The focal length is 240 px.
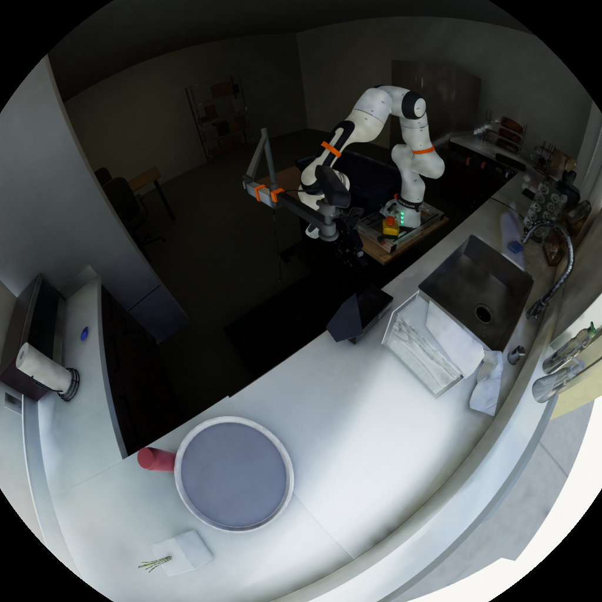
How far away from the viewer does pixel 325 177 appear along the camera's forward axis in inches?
16.78

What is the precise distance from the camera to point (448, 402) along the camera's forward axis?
57.3 cm

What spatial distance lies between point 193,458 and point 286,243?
213.3 cm

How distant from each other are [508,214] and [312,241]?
1471mm

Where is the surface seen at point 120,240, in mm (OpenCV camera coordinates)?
(-1087, -362, 1159)

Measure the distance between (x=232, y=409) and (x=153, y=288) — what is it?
4.195 ft

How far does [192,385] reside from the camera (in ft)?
5.215

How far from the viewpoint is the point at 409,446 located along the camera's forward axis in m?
0.524

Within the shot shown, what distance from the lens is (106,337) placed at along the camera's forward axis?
973 mm

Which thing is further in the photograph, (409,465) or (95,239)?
(95,239)

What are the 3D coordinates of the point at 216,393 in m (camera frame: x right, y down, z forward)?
(-0.584, 0.641, 1.541)

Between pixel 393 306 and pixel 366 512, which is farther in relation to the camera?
pixel 393 306

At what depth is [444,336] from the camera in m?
0.520

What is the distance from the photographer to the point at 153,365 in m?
1.401

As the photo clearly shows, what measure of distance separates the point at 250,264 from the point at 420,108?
195.4 centimetres

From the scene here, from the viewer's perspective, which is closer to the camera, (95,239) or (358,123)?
(358,123)

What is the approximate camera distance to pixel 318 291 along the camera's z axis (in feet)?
6.463

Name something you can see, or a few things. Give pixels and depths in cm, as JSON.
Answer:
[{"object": "clear pump soap dispenser", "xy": [547, 383], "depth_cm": 38.6}, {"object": "round plate", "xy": [257, 477], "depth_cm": 49.3}, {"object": "red can", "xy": [151, 458], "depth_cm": 44.1}, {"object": "white block", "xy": [183, 548], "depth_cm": 31.8}]
